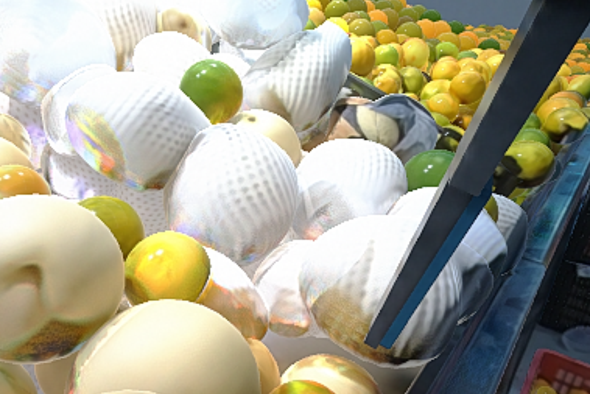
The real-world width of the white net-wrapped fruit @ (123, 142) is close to 0.079 meters.
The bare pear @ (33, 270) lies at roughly 0.192 meters from the camera.
